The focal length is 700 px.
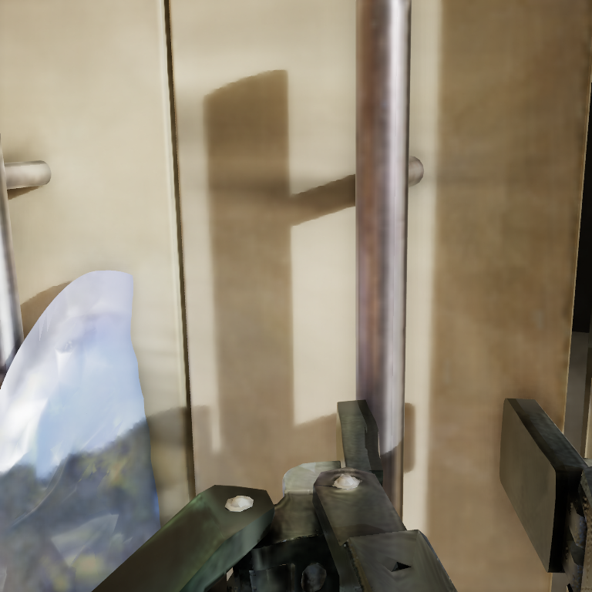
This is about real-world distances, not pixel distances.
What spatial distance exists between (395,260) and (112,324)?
0.106 meters

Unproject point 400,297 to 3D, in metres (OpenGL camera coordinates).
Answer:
(0.024, 0.000, -0.162)

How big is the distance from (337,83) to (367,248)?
0.052 meters

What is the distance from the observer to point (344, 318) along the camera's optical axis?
0.199m

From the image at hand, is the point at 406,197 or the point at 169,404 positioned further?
the point at 169,404

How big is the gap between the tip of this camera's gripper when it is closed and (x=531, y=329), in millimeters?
39

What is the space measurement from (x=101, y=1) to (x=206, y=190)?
0.063 m

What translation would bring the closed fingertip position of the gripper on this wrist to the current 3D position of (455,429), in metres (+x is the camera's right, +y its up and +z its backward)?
(0.011, -0.003, -0.024)

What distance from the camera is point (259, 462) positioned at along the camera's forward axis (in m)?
0.221

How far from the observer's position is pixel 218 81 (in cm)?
19.8

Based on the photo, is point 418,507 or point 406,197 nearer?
point 406,197

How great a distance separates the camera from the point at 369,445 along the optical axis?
0.141 m

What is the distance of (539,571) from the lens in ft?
0.632

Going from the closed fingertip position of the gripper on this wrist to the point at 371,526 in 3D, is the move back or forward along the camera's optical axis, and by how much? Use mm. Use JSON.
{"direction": "back", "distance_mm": 60}

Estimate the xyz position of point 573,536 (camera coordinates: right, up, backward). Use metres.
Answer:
(0.049, -0.043, -0.126)

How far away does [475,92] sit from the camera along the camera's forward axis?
0.563 ft

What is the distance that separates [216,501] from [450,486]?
0.328 ft

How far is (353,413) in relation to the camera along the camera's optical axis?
0.157 meters

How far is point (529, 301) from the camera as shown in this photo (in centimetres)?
17.8

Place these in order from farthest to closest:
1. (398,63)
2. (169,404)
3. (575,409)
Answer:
(575,409)
(169,404)
(398,63)

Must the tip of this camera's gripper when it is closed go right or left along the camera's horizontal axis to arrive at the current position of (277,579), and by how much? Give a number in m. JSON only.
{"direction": "left", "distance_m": 0.036}

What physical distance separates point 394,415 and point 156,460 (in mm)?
103

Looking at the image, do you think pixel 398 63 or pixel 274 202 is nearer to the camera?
pixel 398 63

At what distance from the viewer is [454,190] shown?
0.179m

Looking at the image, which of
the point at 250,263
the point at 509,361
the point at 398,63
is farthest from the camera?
the point at 250,263

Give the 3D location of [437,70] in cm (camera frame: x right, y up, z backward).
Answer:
(3.5, 5.6, -17.4)

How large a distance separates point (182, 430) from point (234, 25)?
0.126m
